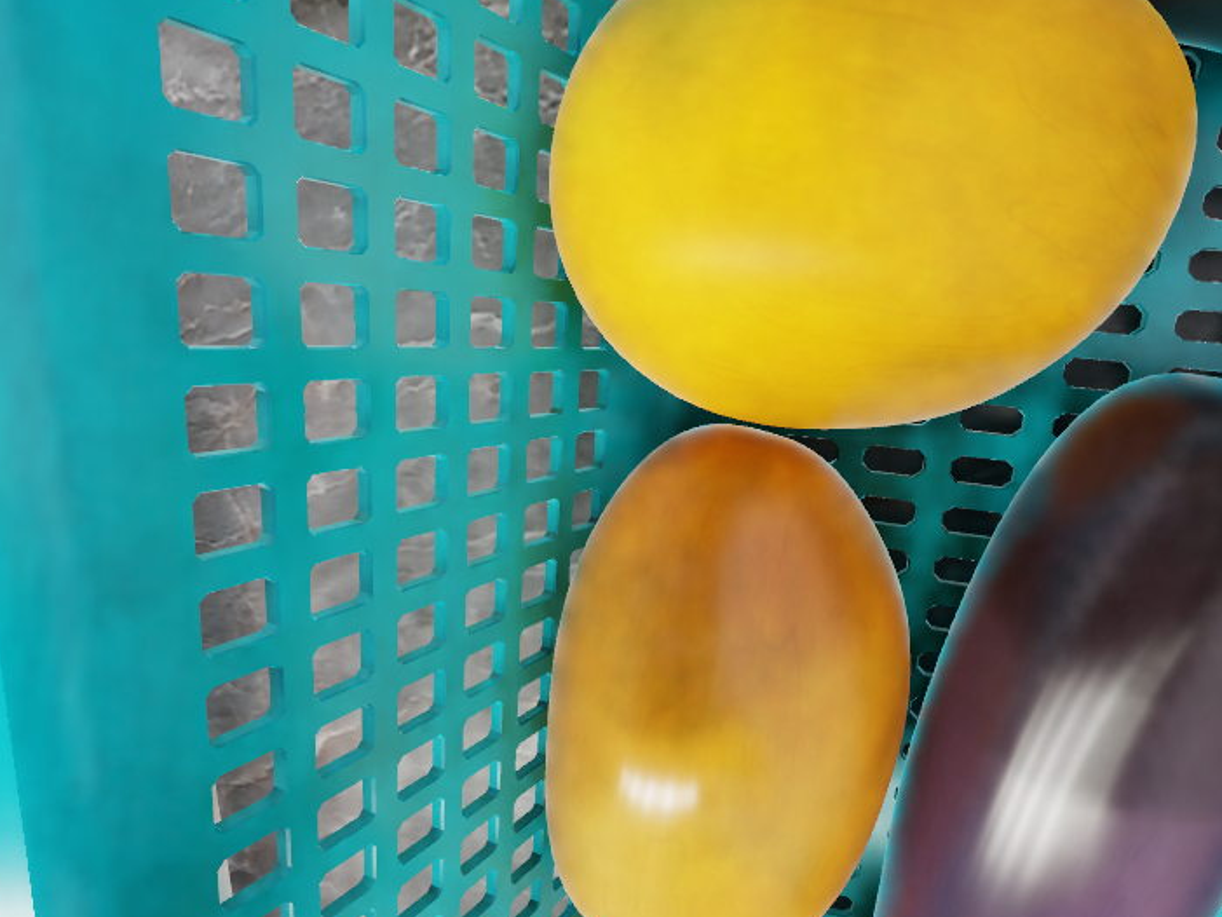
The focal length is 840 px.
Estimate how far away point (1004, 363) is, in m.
0.107
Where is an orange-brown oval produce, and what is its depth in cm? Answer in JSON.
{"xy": [748, 715], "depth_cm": 11.7}
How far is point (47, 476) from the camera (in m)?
0.070
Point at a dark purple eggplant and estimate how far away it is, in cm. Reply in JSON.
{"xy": [1132, 663], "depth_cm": 10.7}
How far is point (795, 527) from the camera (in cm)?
12.2
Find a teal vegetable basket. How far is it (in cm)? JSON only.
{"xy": [6, 393], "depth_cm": 6.7}
